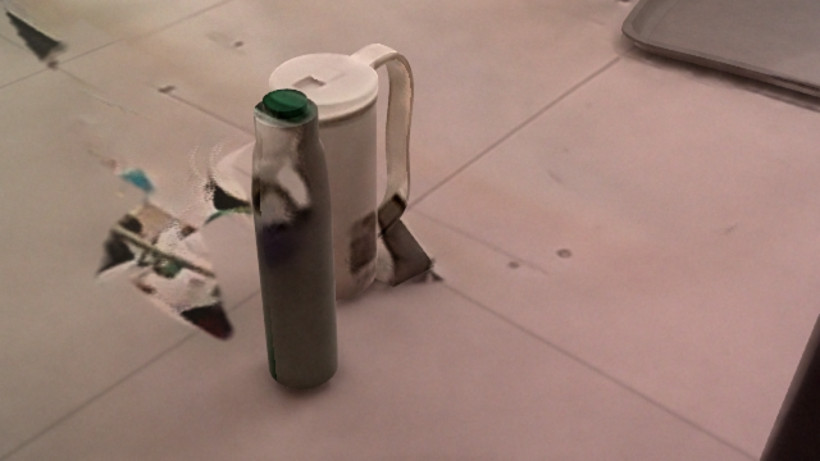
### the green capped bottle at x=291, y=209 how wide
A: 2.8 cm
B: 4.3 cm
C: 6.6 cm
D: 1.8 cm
C

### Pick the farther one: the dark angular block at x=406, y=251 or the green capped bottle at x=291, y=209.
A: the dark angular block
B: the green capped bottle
A

